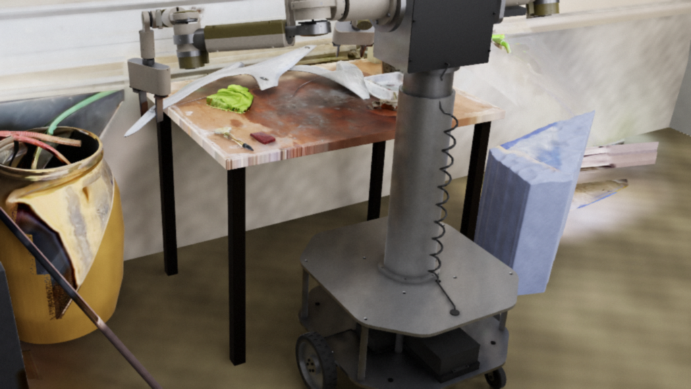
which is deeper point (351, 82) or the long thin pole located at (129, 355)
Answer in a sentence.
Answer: Of point (351, 82) and the long thin pole located at (129, 355), the one sitting further away is point (351, 82).
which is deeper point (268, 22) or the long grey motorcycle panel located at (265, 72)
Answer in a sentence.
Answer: Of point (268, 22) and the long grey motorcycle panel located at (265, 72), the one sitting further away is the long grey motorcycle panel located at (265, 72).
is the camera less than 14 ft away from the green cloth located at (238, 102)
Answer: Yep
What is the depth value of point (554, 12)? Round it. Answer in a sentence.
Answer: The z-distance from the camera to point (554, 12) is 7 ft.
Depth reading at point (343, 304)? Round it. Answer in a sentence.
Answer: Point (343, 304) has a depth from the camera of 7 ft.
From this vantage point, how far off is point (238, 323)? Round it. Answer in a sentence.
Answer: The distance from the camera to point (238, 323) is 8 ft.
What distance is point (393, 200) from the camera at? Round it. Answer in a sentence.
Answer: The range from the camera to point (393, 200) is 7 ft.
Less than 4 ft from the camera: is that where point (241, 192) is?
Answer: Nope
